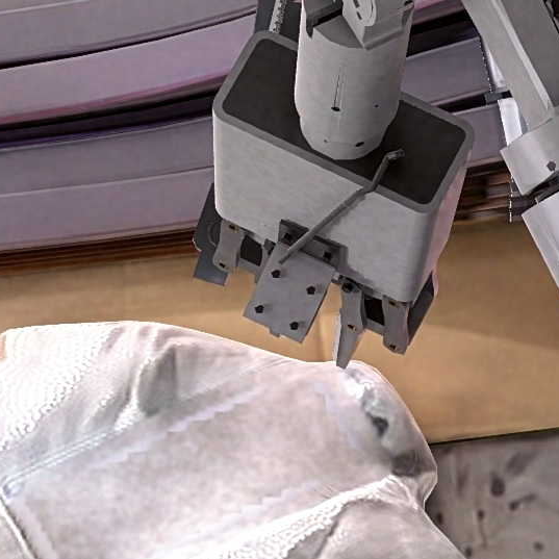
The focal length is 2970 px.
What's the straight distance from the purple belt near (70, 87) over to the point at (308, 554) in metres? Approximately 0.30 m
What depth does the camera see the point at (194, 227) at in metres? Approximately 1.55 m
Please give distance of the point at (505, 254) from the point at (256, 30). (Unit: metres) Approximately 0.21 m
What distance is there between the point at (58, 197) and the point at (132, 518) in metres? Approximately 0.20 m
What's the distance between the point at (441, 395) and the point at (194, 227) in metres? Approximately 0.16 m
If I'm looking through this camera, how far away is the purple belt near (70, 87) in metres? Approximately 1.57 m
